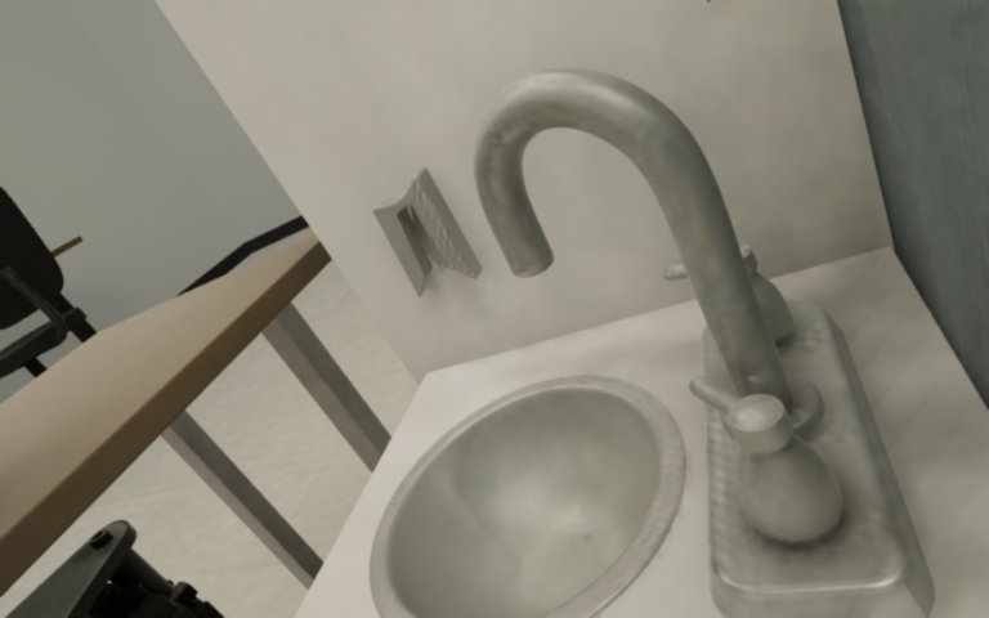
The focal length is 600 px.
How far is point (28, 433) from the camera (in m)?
0.436
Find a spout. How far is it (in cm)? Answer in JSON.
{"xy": [551, 93], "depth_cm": 19.0}
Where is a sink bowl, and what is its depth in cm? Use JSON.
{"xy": [559, 527], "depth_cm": 33.1}
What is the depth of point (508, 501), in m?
0.346
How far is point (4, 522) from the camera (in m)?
0.293
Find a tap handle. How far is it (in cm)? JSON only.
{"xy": [810, 511], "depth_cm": 17.4}
